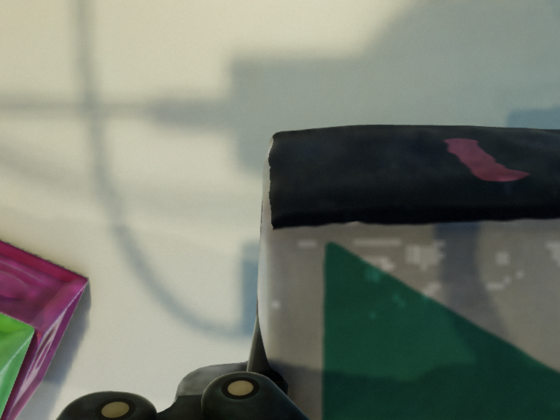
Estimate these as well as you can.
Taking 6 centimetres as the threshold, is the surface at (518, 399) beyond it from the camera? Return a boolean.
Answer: true
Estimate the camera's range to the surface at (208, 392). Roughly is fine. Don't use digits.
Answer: twelve centimetres
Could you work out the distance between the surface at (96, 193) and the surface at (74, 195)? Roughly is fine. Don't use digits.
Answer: one centimetre
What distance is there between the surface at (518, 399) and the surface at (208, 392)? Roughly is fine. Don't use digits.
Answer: five centimetres
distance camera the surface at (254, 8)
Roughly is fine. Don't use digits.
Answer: twenty-eight centimetres
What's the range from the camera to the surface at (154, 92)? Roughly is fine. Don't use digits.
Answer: twenty-nine centimetres
